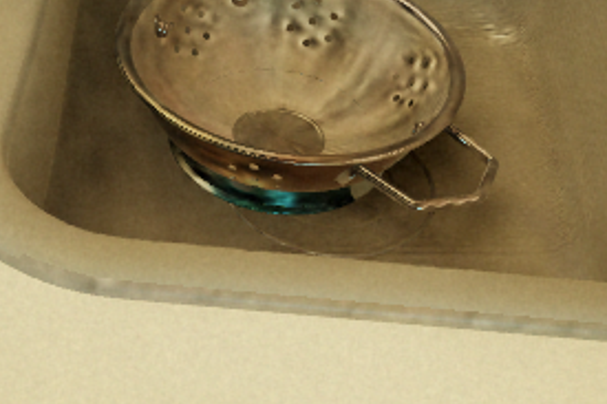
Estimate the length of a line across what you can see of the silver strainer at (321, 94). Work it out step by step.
Actual span ≈ 9.5 cm
Opposite edges: (115, 49), (454, 123)
Span in pixels = √((454 − 115)² + (123 − 49)²) = 347 px
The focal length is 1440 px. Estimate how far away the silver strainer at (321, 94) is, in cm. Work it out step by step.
Distance = focal length × actual span / span in pixels = 1440 × 9.5 / 347 = 39.4 cm
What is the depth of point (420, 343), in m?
0.275
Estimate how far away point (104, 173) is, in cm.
40.3
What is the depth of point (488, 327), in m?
0.280
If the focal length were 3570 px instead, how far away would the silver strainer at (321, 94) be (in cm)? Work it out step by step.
Distance = focal length × actual span / span in pixels = 3570 × 9.5 / 347 = 97.7 cm
